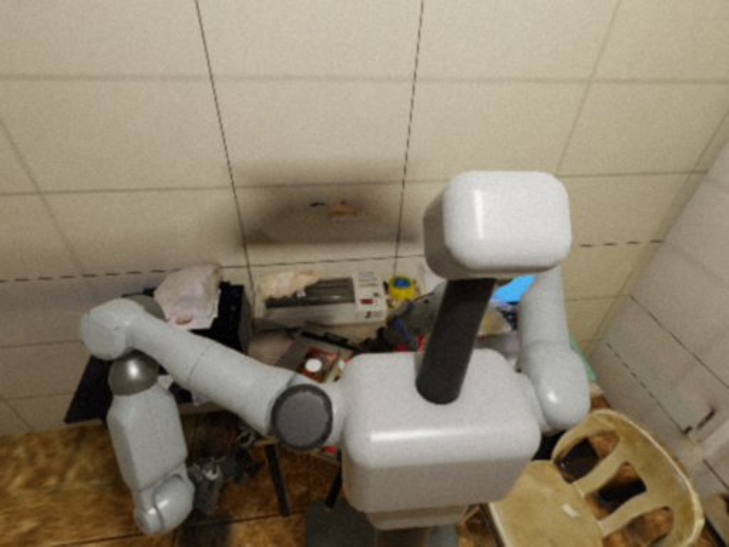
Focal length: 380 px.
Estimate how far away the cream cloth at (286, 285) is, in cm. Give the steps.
Physical size ≈ 20.4 cm
Endpoints: (265, 289), (317, 281)
Apparent size = √((317 − 265)² + (289 − 281)²) = 53 px
Depth = focal length × physical size / apparent size = 380 × 20.4 / 53 = 146.3 cm
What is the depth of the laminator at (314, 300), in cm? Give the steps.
Physical size ≈ 50.0 cm
Endpoints: (255, 304), (385, 297)
Apparent size = √((385 − 255)² + (304 − 297)²) = 130 px
Depth = focal length × physical size / apparent size = 380 × 50.0 / 130 = 146.2 cm
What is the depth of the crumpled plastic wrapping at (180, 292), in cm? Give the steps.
Physical size ≈ 22.6 cm
Endpoints: (153, 292), (217, 292)
Apparent size = 217 − 153 = 64 px
Depth = focal length × physical size / apparent size = 380 × 22.6 / 64 = 134.2 cm
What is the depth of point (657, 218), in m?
1.699
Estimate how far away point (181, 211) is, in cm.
134.1
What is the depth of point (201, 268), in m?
1.439
